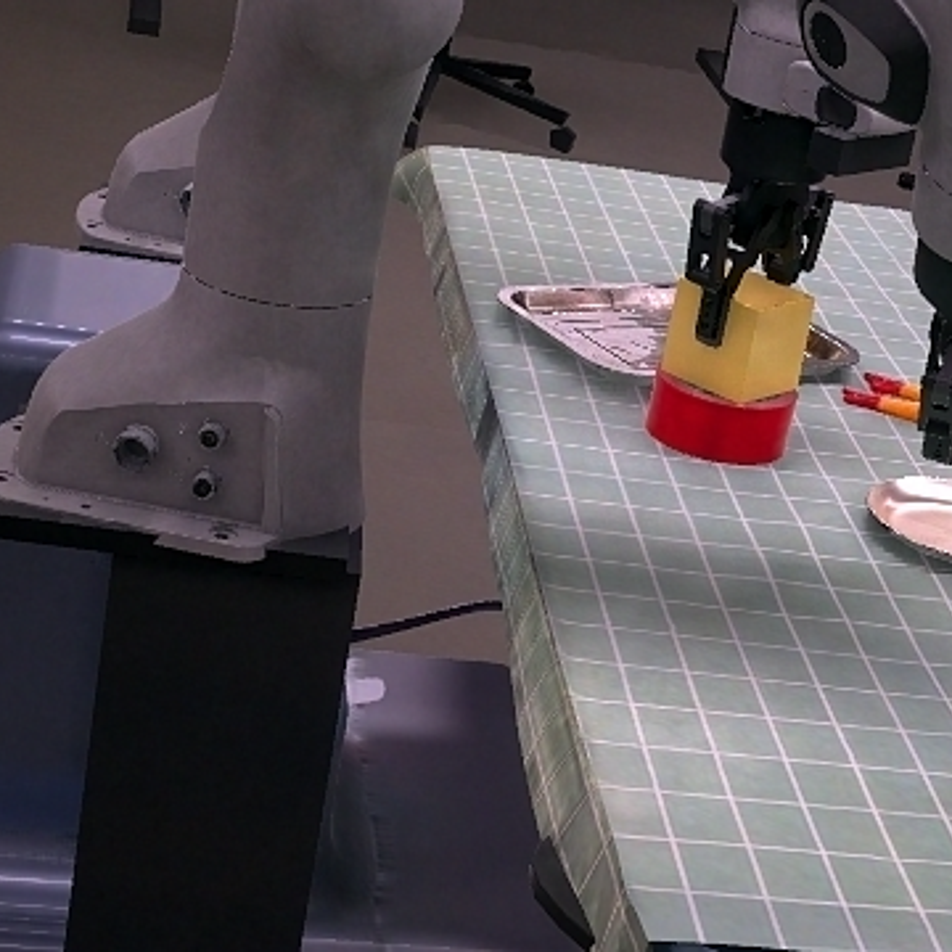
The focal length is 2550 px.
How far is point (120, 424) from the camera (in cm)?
143.1
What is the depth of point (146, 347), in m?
1.44
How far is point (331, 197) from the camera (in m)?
1.40
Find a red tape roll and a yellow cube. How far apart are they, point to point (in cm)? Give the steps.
Red tape roll: pixel (739, 440), depth ≈ 174.7 cm
Yellow cube: pixel (752, 331), depth ≈ 172.2 cm
Offset across the image ≈ 7.4 cm
Depth offset = 174.7 - 172.2 = 2.5 cm
Distance = √(offset across the image² + depth offset²) = √(7.4² + 2.5²) = 7.8 cm
